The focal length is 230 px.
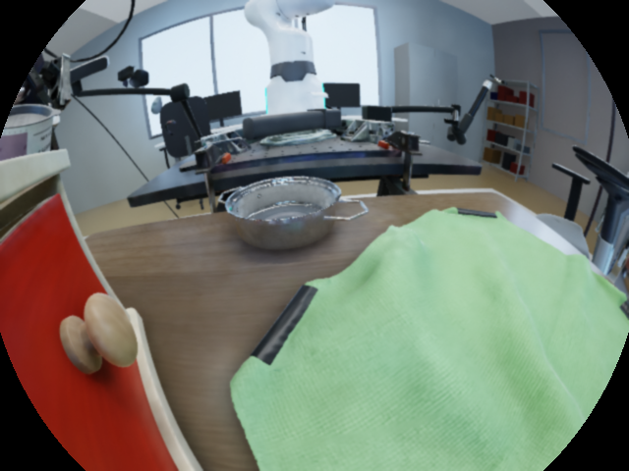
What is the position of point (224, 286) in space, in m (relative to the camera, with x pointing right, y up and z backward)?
(-0.059, -0.033, -0.138)

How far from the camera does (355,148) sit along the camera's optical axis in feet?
1.081

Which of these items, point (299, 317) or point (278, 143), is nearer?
point (299, 317)

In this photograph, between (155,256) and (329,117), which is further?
(329,117)

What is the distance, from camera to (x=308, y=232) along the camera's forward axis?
0.165 m

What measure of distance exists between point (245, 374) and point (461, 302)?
117 millimetres

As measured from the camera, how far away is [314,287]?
0.397ft

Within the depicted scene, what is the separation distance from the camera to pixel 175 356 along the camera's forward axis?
91mm

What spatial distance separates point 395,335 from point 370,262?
2.02 inches

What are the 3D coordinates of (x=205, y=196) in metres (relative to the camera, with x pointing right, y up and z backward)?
(-0.197, 0.071, -0.376)

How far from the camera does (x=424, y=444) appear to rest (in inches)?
2.02

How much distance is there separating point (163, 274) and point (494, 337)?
222mm

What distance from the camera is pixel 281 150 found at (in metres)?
0.343

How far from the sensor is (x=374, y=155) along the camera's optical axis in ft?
1.052

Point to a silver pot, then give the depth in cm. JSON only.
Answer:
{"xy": [251, 207], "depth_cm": 22.2}

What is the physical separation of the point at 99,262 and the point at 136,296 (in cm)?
10.4

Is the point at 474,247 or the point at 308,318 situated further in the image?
the point at 474,247

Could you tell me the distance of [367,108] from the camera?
17.23 inches
